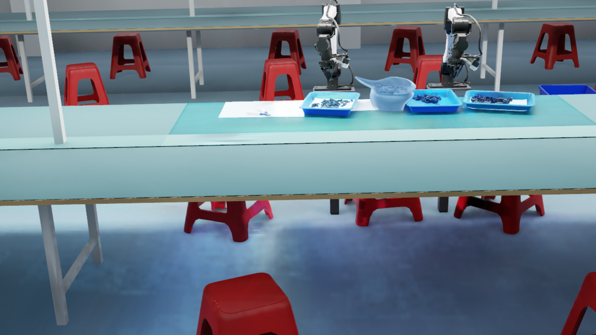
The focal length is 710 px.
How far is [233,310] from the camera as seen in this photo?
89.88 inches

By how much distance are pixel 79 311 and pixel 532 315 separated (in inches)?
77.45

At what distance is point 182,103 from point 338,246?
1.092 meters

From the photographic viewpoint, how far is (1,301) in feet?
10.653

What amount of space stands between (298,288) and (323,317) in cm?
27.6

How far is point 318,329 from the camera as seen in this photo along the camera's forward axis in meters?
2.969

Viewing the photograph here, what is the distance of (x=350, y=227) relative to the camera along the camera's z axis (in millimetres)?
3905

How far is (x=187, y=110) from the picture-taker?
3.553 metres

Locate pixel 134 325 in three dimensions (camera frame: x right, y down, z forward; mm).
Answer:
(-694, 674, 3028)

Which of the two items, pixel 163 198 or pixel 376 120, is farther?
pixel 376 120

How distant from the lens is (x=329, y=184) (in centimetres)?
254.6

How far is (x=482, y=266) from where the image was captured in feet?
11.317

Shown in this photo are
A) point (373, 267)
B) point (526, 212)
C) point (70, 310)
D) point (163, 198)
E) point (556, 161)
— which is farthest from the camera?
point (526, 212)

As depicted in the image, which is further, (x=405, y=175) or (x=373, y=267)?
(x=373, y=267)

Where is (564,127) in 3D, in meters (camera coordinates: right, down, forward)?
(1.162, -0.176, 3.106)

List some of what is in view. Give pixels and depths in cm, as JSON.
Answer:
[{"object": "blue tray", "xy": [338, 110], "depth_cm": 336.4}, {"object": "flat rectangular sheet", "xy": [237, 110], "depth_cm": 352.2}, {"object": "red stool", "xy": [238, 214], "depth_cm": 374.6}, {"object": "translucent container", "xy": [384, 98], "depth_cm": 339.8}]

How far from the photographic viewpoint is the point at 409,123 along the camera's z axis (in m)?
3.226

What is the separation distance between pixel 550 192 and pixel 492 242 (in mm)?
1282
